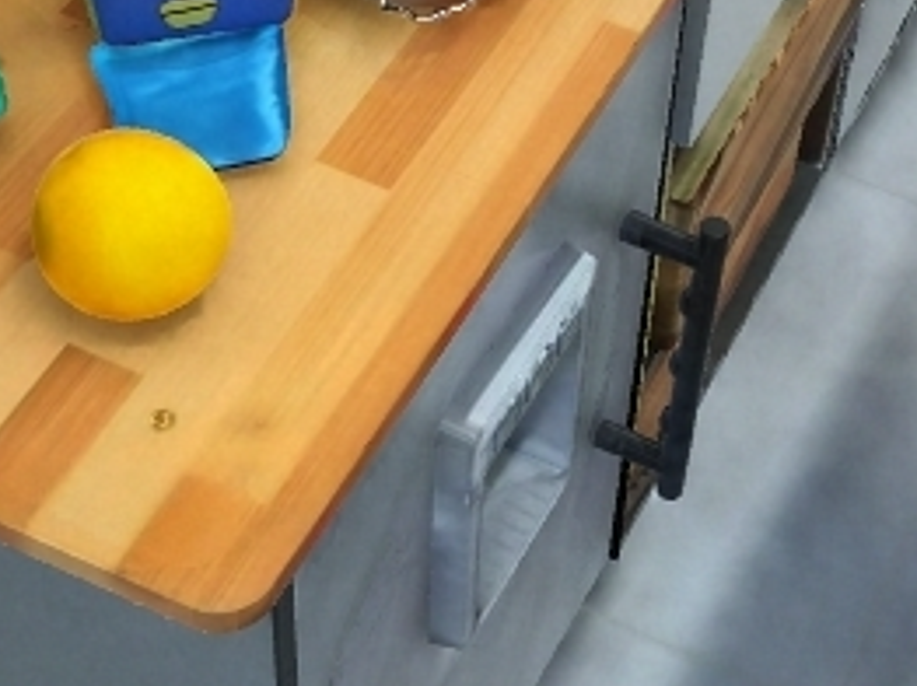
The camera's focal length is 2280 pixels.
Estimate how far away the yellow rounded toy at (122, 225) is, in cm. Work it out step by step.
Physical size ≈ 6.2 cm
Edge pixels: (32, 225), (230, 225)
Size in the image = 230 - 32 = 198 px
Depth = focal length * physical size / size in the image = 2280 * 6.2 / 198 = 71.4 cm
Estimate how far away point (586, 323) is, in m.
0.980
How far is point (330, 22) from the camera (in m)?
0.876
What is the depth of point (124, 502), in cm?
71.7
